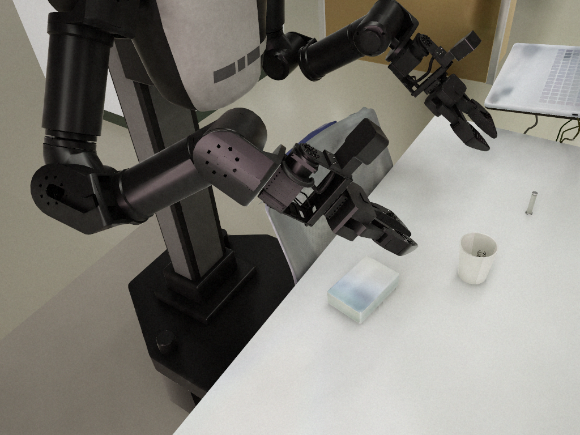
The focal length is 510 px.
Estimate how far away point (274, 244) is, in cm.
176.1
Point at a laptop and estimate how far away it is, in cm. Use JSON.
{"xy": [546, 71], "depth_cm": 129.6}
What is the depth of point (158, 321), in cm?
154.7
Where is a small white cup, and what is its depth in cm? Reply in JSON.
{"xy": [477, 272], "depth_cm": 95.8}
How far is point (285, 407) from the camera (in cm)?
82.8
